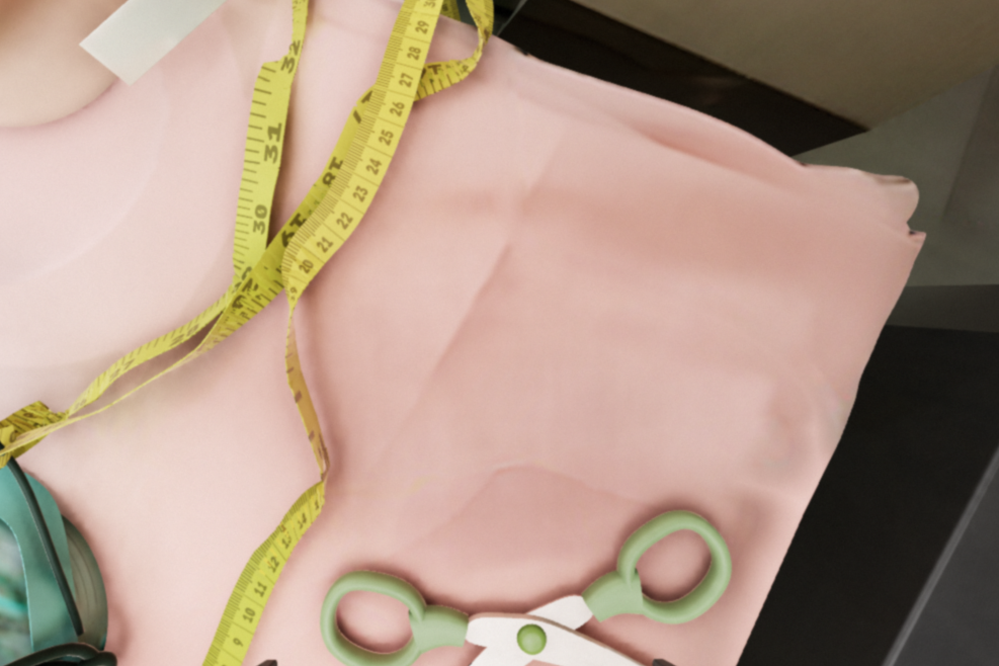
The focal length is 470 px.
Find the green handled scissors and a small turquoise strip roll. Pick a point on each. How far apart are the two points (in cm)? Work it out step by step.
Green handled scissors: at (506, 649), depth ≈ 16.3 cm
Small turquoise strip roll: at (15, 617), depth ≈ 15.1 cm
Gap across the image ≈ 16.1 cm
Depth gap = 16.3 - 15.1 = 1.2 cm
Distance = √(gap across the image² + depth gap²) = √(16.1² + 1.2²) = 16.1 cm
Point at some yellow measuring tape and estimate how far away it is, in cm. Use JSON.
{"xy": [396, 90], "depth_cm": 15.5}
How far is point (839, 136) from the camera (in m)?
0.383
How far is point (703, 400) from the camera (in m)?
0.168
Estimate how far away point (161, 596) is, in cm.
17.3
